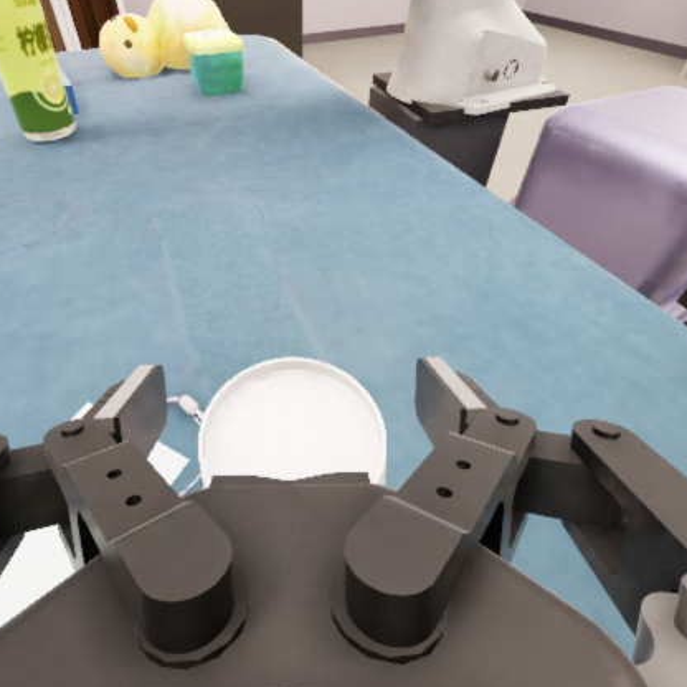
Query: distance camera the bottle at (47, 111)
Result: 0.40 metres
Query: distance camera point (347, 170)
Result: 0.41 metres
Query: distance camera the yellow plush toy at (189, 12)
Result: 0.55 metres
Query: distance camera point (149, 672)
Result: 0.05 metres
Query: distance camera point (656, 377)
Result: 0.27 metres
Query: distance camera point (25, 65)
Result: 0.36 metres
